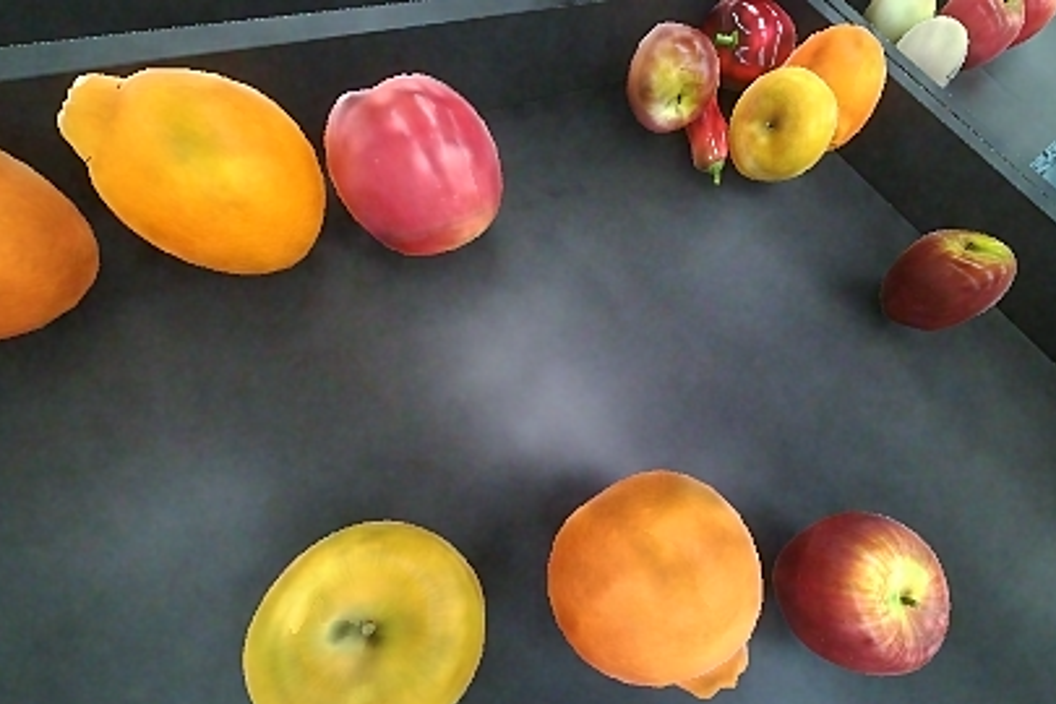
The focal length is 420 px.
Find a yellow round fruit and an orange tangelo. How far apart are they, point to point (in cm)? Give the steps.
Yellow round fruit: at (783, 102), depth ≈ 34.0 cm
Orange tangelo: at (647, 556), depth ≈ 16.4 cm
Offset in the image plane ≈ 33.4 cm
Depth offset = 34.0 − 16.4 = 17.6 cm
Total distance = √(offset in the image plane² + depth offset²) = √(33.4² + 17.6²) = 37.8 cm
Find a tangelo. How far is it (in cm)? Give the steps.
Position in the image: (264, 215)
Edges: (156, 245), (229, 81)
Apparent size = √((229 − 156)² + (245 − 81)²) = 180 px
Real size ≈ 8.7 cm
Distance from the camera = focal length × real size / apparent size = 420 × 8.7 / 180 = 20.3 cm
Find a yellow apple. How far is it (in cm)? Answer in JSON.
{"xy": [350, 645], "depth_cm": 14.8}
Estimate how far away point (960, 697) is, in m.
0.262
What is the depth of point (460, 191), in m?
0.236
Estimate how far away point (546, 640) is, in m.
0.225
